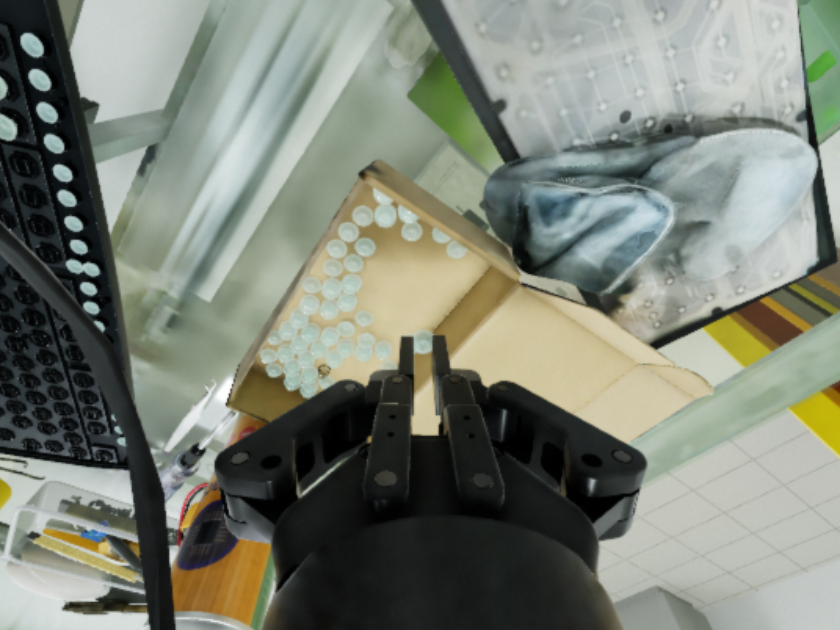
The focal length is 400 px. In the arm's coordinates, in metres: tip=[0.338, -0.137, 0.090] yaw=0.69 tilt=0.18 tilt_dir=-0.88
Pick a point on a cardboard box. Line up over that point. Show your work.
Cardboard box: pixel (621, 392)
Where the gripper would land: (419, 277)
Offset right in the picture ≈ 0.138 m
Offset up in the picture ≈ -0.066 m
Picture right, in the arm's axes = (cos(yaw), sin(yaw)) = (cos(0.69), sin(0.69)) = (0.771, 0.637)
Picture up, in the arm's axes = (-sin(yaw), cos(yaw)) = (-0.637, 0.771)
Move = offset right · picture right + offset up · picture up = 0.138 · (0.771, 0.637) + (-0.066) · (-0.637, 0.771) = (0.148, 0.037) m
Target = tip + move = (0.338, -0.137) + (0.148, 0.037) = (0.486, -0.100) m
Distance to move = √(0.148² + 0.037²) = 0.153 m
Lined up before moving (within 0.02 m)? 0.153 ≥ 0.02, so no
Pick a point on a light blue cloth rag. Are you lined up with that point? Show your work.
Light blue cloth rag: pixel (618, 190)
Where the gripper would land: (419, 277)
Offset right in the picture ≈ 0.106 m
Offset up in the picture ≈ 0.068 m
Picture right, in the arm's axes = (cos(yaw), sin(yaw)) = (cos(0.69), sin(0.69)) = (0.771, 0.637)
Picture up, in the arm's axes = (-sin(yaw), cos(yaw)) = (-0.637, 0.771)
Move = offset right · picture right + offset up · picture up = 0.106 · (0.771, 0.637) + 0.068 · (-0.637, 0.771) = (0.038, 0.120) m
Target = tip + move = (0.338, -0.137) + (0.038, 0.120) = (0.376, -0.017) m
Distance to move = √(0.038² + 0.120²) = 0.126 m
Lined up (within 0.02 m)? 0.126 ≥ 0.02, so no
